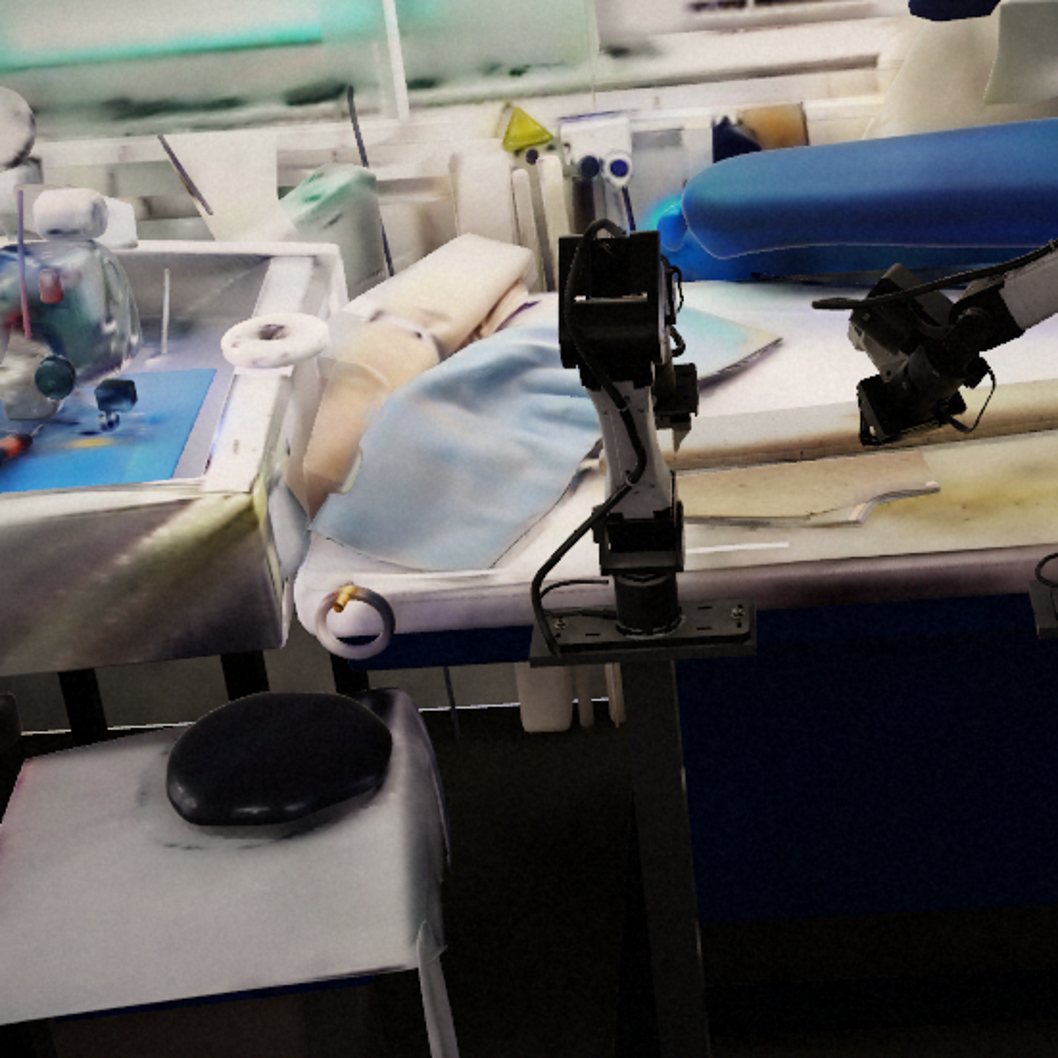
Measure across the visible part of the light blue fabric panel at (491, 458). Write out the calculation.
True size ~ 23.6 cm
Opposite edges: (392, 391), (556, 503)
Apparent size = sqrt((556 - 392)**2 + (503 - 391)**2) = 199 px
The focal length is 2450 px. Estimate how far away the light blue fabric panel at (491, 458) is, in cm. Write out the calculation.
Distance from the camera = focal length * true size / apparent size = 2450 * 23.6 / 199 = 290.6 cm
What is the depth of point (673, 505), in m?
2.37
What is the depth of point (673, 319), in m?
2.46
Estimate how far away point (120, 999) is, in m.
2.20
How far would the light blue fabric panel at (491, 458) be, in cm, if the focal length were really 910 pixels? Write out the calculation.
Distance from the camera = focal length * true size / apparent size = 910 * 23.6 / 199 = 107.9 cm
